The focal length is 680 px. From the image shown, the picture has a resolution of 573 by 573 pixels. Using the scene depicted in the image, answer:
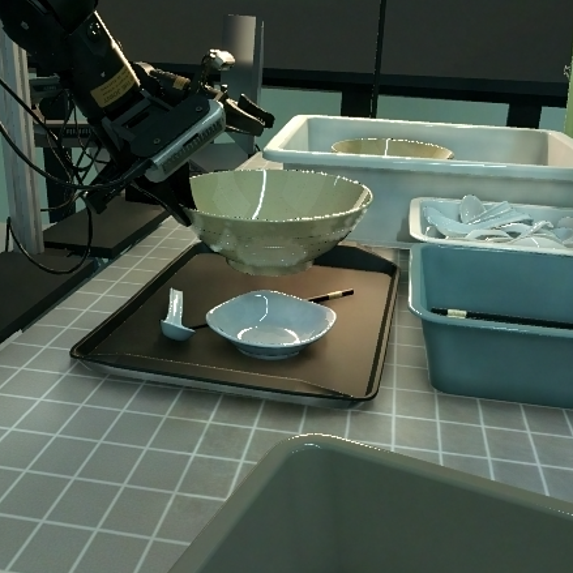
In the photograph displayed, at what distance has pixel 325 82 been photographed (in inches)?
95.46

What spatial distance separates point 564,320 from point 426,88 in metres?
1.761

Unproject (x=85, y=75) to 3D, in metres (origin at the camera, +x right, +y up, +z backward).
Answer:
(-0.163, 0.172, -0.547)

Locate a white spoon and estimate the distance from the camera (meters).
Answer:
(169, 324), 0.678 meters

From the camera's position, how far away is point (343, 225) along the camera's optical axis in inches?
26.50

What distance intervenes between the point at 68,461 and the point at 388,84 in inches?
82.95

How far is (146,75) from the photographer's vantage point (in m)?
1.117

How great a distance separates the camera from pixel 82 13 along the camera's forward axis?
53.7 cm

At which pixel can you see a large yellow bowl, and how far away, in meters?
[256,243], 0.657 meters

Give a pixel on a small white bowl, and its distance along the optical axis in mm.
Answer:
[252, 312], 761 mm

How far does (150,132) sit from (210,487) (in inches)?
11.21

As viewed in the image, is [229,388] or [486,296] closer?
[229,388]

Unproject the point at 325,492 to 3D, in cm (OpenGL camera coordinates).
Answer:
(2.4, -12.6, -41.6)

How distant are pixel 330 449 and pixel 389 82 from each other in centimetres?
216.5

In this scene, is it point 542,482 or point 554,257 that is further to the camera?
point 554,257

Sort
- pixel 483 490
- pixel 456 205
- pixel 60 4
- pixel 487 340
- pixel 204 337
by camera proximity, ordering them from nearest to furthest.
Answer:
pixel 483 490 < pixel 60 4 < pixel 487 340 < pixel 204 337 < pixel 456 205

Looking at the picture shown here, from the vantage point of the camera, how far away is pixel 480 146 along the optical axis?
1.315 m

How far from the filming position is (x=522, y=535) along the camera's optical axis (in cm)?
37.4

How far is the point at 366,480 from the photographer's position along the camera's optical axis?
40.6 centimetres

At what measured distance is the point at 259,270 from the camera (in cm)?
71.8
